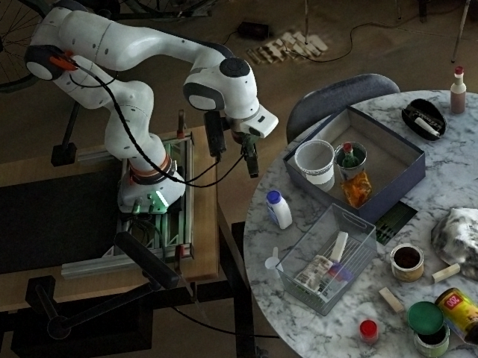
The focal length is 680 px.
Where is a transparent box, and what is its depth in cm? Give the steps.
Pixel: (328, 230)
Opposite edges: (302, 235), (356, 279)
Size in pixels = √((356 − 302)² + (279 − 235)²) = 70 px
Actual size ≈ 19.0 cm
Depth = focal length × actual size / size in pixels = 680 × 19.0 / 70 = 184.6 cm
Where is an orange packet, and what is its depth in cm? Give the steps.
Pixel: (357, 195)
Opposite edges: (351, 177), (364, 201)
Size in pixels = √((364 − 351)² + (201 − 177)²) = 27 px
Actual size ≈ 7.8 cm
Depth = focal length × actual size / size in pixels = 680 × 7.8 / 27 = 196.4 cm
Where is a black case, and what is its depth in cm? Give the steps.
Pixel: (419, 106)
Opposite edges: (413, 131), (436, 108)
Size in pixels = √((436 − 413)² + (131 − 108)²) = 33 px
Actual size ≈ 10.3 cm
Depth = focal length × actual size / size in pixels = 680 × 10.3 / 33 = 212.2 cm
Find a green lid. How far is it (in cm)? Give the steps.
Pixel: (417, 318)
Opposite edges: (407, 318), (444, 318)
Size in pixels = 444 − 407 = 37 px
Actual size ≈ 8.8 cm
Depth = focal length × actual size / size in pixels = 680 × 8.8 / 37 = 161.7 cm
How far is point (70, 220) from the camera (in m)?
2.26
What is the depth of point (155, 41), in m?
1.66
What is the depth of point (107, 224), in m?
2.21
